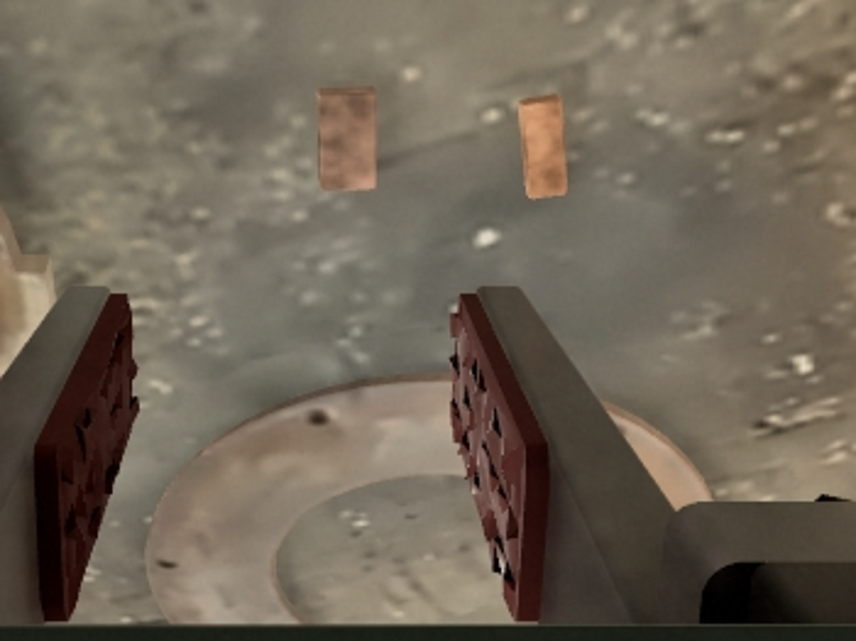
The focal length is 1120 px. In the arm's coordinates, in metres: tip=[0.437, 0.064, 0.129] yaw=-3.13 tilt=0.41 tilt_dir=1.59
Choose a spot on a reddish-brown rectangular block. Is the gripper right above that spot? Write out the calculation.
Reddish-brown rectangular block: pixel (343, 133)
Going straight down, the gripper lands at: (293, 183)
Offset right in the picture ≈ 0.007 m
Offset up in the picture ≈ 0.011 m
Picture right, in the arm's axes = (cos(yaw), sin(yaw)) = (cos(-3.13), sin(-3.13)) = (-1.000, -0.012)
Picture up, in the arm's axes = (-sin(yaw), cos(yaw)) = (0.012, -1.000)
Move = offset right · picture right + offset up · picture up = 0.007 · (-1.000, -0.012) + 0.011 · (0.012, -1.000) = (-0.007, -0.011) m
New position = tip + move = (0.437, 0.064) + (-0.007, -0.011) = (0.430, 0.053) m
Length of the move = √((-0.007)² + (-0.011)²) = 0.013 m
Lined up (within 0.02 m)? 0.013 < 0.02, so yes
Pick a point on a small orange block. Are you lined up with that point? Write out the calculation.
Small orange block: pixel (541, 184)
Going straight down, the gripper lands at: (293, 183)
Offset right in the picture ≈ 0.034 m
Offset up in the picture ≈ 0.002 m
Picture right, in the arm's axes = (cos(yaw), sin(yaw)) = (cos(-3.13), sin(-3.13)) = (-1.000, -0.012)
Picture up, in the arm's axes = (-sin(yaw), cos(yaw)) = (0.012, -1.000)
Move = offset right · picture right + offset up · picture up = 0.034 · (-1.000, -0.012) + 0.002 · (0.012, -1.000) = (-0.034, -0.002) m
New position = tip + move = (0.437, 0.064) + (-0.034, -0.002) = (0.403, 0.062) m
Length of the move = √((-0.034)² + (-0.002)²) = 0.034 m
Lined up (within 0.02 m)? 0.034 ≥ 0.02, so no
